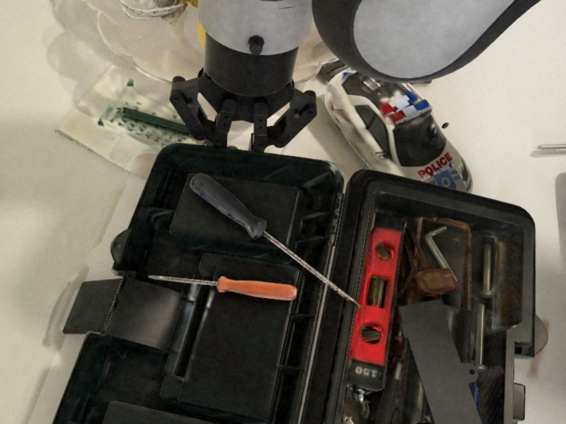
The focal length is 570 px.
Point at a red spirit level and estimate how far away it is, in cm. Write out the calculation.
Position in the image: (378, 323)
Edge pixels: (365, 388), (388, 215)
Size in pixels = sqrt((388 - 365)^2 + (388 - 215)^2) = 175 px
Real size: about 14.4 cm
Depth = focal length * real size / size in pixels = 570 * 14.4 / 175 = 46.9 cm
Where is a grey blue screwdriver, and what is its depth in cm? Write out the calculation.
Position in the image: (203, 186)
Edge pixels: (193, 176), (355, 306)
Size in pixels = sqrt((355 - 193)^2 + (306 - 176)^2) = 208 px
Real size: about 17.5 cm
Depth = focal length * real size / size in pixels = 570 * 17.5 / 208 = 48.0 cm
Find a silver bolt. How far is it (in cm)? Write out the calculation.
Position in the image: (482, 316)
Edge pixels: (477, 304), (480, 372)
Size in pixels = sqrt((480 - 477)^2 + (372 - 304)^2) = 68 px
Real size: about 5.5 cm
Depth = focal length * real size / size in pixels = 570 * 5.5 / 68 = 46.1 cm
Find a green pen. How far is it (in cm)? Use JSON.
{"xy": [141, 115], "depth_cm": 59.7}
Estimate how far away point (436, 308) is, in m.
0.407
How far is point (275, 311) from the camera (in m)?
0.448
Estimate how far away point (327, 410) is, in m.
0.395
